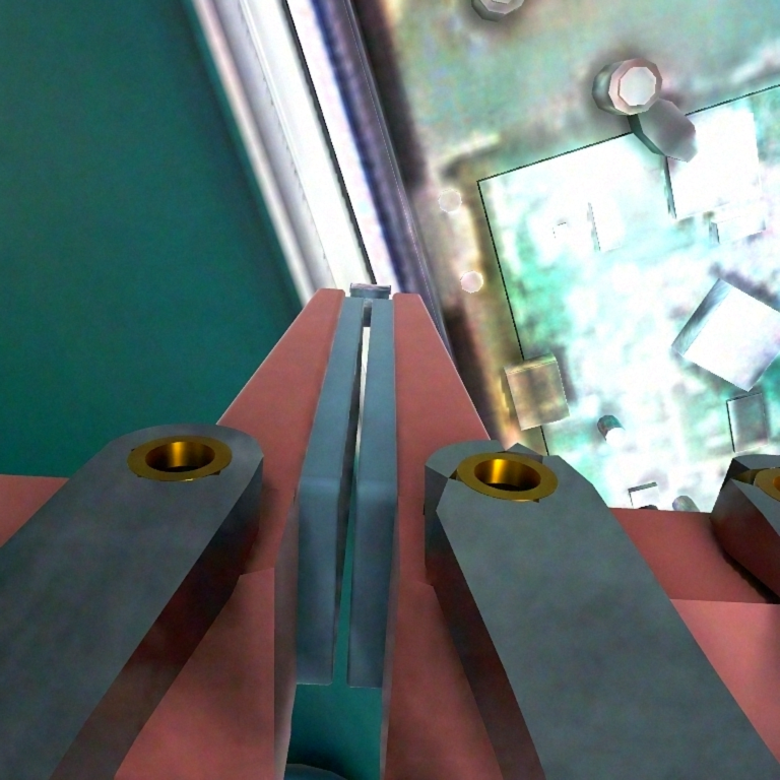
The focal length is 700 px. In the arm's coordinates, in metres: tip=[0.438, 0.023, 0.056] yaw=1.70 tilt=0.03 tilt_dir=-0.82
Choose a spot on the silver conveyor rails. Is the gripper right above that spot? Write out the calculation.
Silver conveyor rails: pixel (334, 233)
Spot straight below the gripper: (379, 275)
Gap right in the picture ≈ -0.010 m
Gap up in the picture ≈ 0.011 m
Picture right, in the arm's axes = (cos(yaw), sin(yaw)) = (cos(1.70), sin(1.70)) = (-0.129, 0.992)
Picture up, in the arm's axes = (-sin(yaw), cos(yaw)) = (-0.992, -0.129)
Move = gap right × picture right + gap up × picture up = -0.010 × (-0.129, 0.992) + 0.011 × (-0.992, -0.129) = (-0.010, -0.011) m
Goal = tip + move = (0.438, 0.023) + (-0.010, -0.011) = (0.428, 0.012) m
Distance to move = √((-0.010)² + (-0.011)²) = 0.015 m
Lined up (within 0.02 m)? 0.015 < 0.02, so yes
